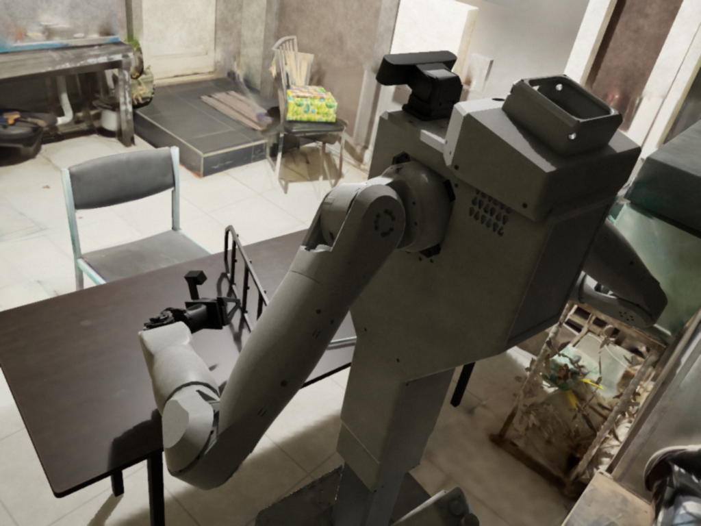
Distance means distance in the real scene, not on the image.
Pixel x=342, y=311 and pixel x=199, y=248 are 1.658 meters apart.
From where the picture was taken, pixel x=350, y=320 is about 1.674 meters away.
The depth gap between pixel x=325, y=337 and the farther pixel x=199, y=248 is 1.553 meters.
The distance between the lens and the grey chair located at x=152, y=251 is 2.390 meters.
By my estimate, pixel x=378, y=181 is 0.983 meters from the camera.
